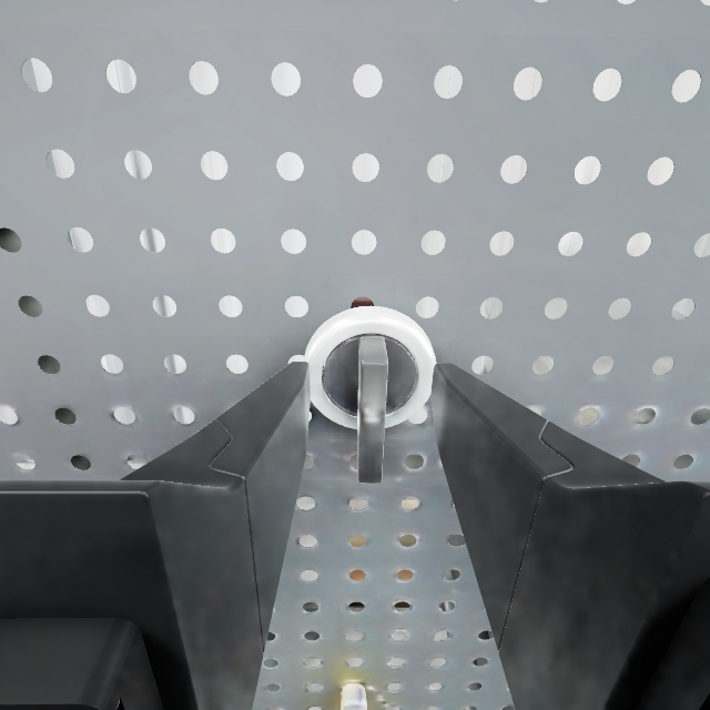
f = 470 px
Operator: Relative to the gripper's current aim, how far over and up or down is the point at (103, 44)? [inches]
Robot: left: 2.0 in and up: 2.7 in
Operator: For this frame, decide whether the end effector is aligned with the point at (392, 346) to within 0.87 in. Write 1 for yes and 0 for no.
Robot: 1
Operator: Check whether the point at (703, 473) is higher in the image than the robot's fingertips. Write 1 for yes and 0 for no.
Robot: 0
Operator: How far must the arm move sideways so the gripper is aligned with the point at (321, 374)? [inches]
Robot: left: 0.5 in
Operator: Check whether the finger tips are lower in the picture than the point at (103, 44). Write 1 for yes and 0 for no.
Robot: 1
